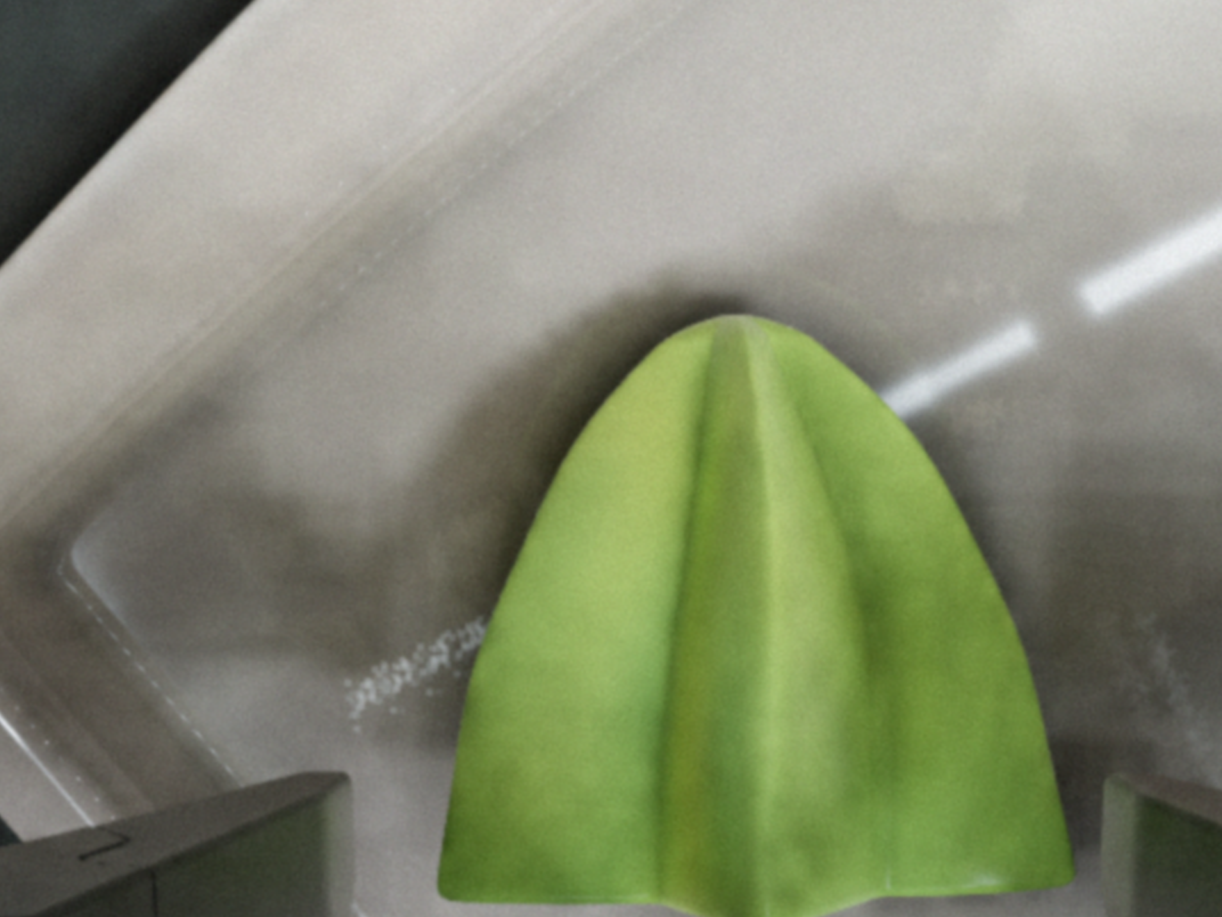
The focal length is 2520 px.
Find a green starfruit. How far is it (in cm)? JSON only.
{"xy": [732, 619], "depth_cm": 18.9}
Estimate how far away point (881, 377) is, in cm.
22.0
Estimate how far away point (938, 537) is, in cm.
20.1
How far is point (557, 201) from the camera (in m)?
0.216
